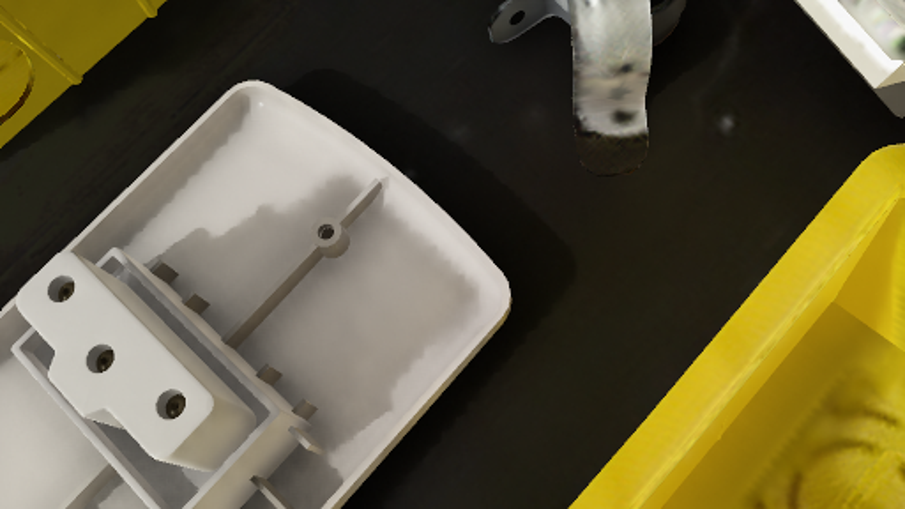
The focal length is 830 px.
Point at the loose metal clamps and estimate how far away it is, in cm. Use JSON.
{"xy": [607, 25], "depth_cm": 15.6}
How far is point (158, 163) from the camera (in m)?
0.17
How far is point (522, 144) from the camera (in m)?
0.17
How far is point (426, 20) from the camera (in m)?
0.19
